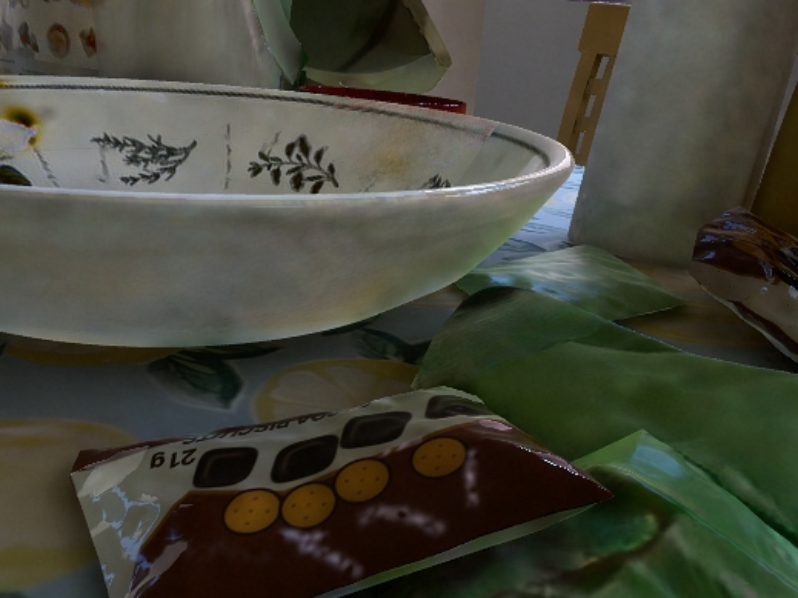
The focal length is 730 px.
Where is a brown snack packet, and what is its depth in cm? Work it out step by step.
Pixel: (412, 486)
Opposite edges: (95, 548), (571, 463)
Size in pixels = √((571 - 95)² + (548 - 463)²) = 484 px
Real size ≈ 9.8 cm
Distance from the camera = focal length · real size / size in pixels = 730 · 9.8 / 484 = 14.8 cm
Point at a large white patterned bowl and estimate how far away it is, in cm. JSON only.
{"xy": [5, 182], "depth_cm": 37.6}
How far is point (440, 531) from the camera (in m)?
0.130
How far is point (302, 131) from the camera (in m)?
0.454
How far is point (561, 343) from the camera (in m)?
0.222
